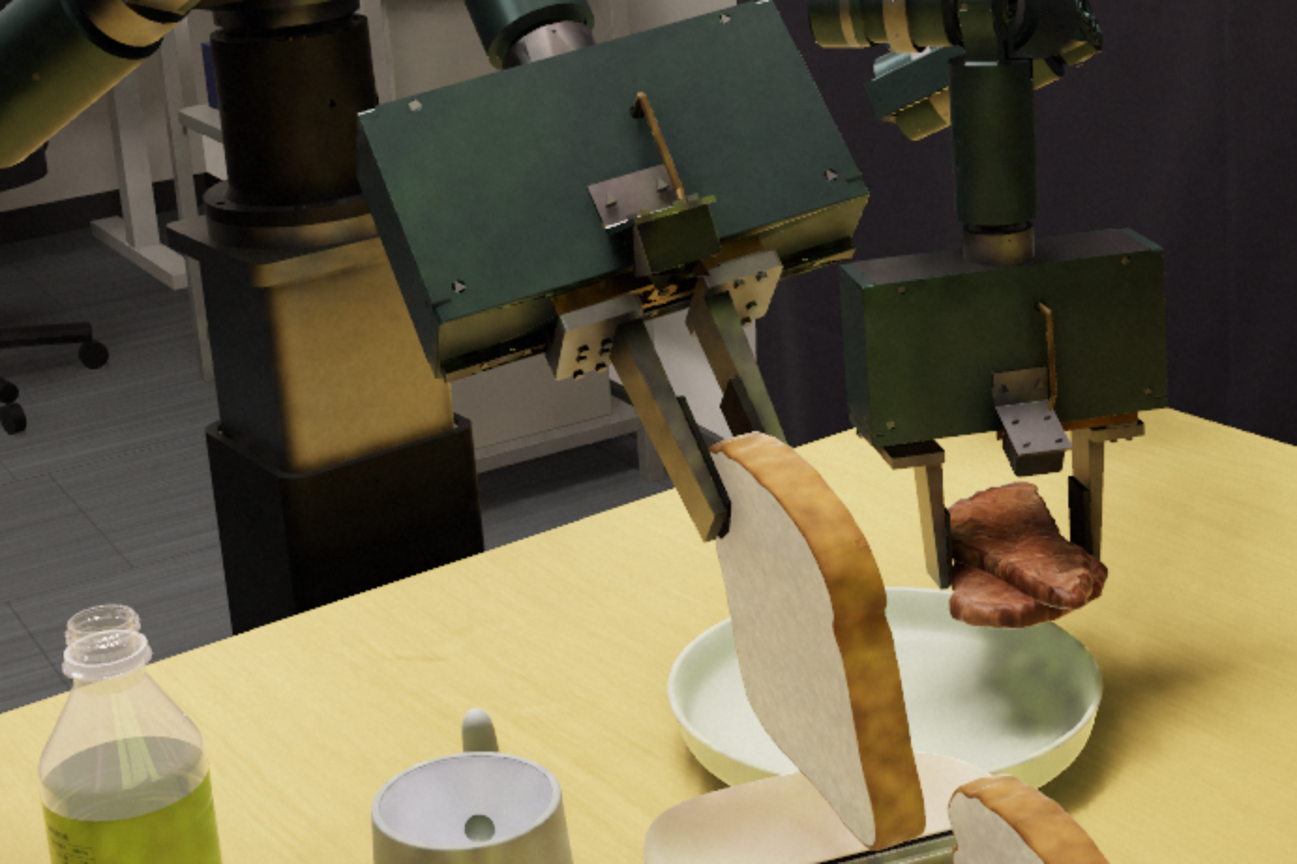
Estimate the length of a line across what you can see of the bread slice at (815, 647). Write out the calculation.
True size: about 12.1 cm
Endpoints: (774, 437), (853, 835)
Size in the image = sqrt((853 - 774)^2 + (835 - 437)^2) = 406 px
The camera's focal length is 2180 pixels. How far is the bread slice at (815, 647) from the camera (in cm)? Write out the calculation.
Depth = focal length * true size / size in the image = 2180 * 12.1 / 406 = 65.0 cm
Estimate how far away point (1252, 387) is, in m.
1.973
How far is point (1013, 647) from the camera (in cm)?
114.2
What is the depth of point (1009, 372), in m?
1.064
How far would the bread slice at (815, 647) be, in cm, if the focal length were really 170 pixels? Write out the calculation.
Depth = focal length * true size / size in the image = 170 * 12.1 / 406 = 5.1 cm
